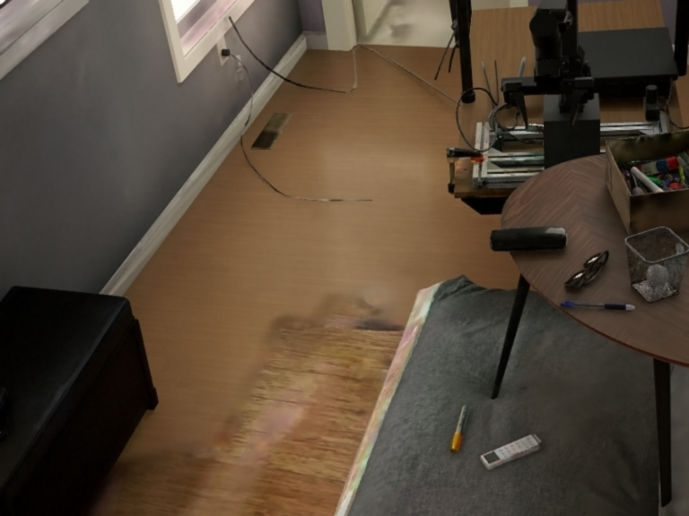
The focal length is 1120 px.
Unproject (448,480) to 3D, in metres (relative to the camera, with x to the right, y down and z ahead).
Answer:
(0.234, 0.502, 2.523)

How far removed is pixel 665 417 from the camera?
2154 mm

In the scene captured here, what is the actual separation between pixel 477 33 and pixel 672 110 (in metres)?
0.772

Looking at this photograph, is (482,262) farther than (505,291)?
Yes

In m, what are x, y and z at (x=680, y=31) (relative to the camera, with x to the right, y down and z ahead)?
(0.932, -0.628, 3.105)

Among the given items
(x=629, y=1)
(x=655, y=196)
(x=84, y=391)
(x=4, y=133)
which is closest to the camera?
(x=655, y=196)

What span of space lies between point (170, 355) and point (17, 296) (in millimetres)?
586

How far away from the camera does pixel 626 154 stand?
2501 mm

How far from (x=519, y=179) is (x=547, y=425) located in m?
0.672

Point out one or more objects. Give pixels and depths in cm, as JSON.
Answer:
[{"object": "white remote control", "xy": [529, 443], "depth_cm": 254.8}, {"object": "black eyeglass case", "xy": [553, 236], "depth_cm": 234.3}, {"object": "sunglasses", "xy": [570, 282], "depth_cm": 222.6}, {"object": "mesh pen cup", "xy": [662, 292], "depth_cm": 215.9}]

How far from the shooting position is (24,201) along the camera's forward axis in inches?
135.57

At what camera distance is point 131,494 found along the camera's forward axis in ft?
10.667

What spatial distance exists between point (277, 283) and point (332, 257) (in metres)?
0.230

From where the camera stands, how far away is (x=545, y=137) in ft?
9.293

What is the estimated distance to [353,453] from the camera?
327.1cm

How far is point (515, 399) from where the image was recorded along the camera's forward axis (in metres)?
2.697

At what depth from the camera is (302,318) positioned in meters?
3.797

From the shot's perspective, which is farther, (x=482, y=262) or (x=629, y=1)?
(x=482, y=262)
